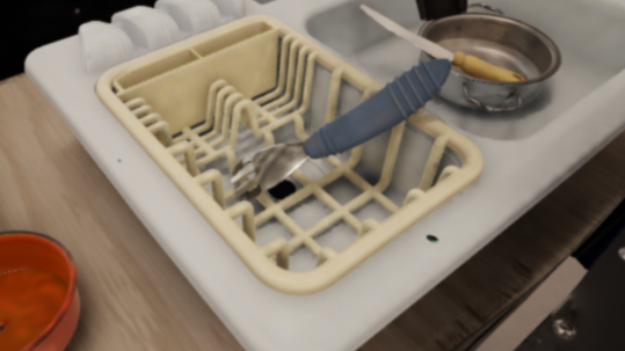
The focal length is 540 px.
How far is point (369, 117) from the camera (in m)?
0.28
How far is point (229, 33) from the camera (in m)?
0.35
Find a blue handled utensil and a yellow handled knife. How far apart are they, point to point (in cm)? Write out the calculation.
Blue handled utensil: pixel (321, 143), depth ≈ 29.2 cm
Yellow handled knife: pixel (500, 74), depth ≈ 38.2 cm
Gap across the image ≈ 14.7 cm
Depth gap = 38.2 − 29.2 = 9.0 cm
Total distance = √(gap across the image² + depth gap²) = √(14.7² + 9.0²) = 17.2 cm
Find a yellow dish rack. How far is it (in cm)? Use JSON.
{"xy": [143, 99], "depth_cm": 29.9}
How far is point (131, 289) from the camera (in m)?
0.31
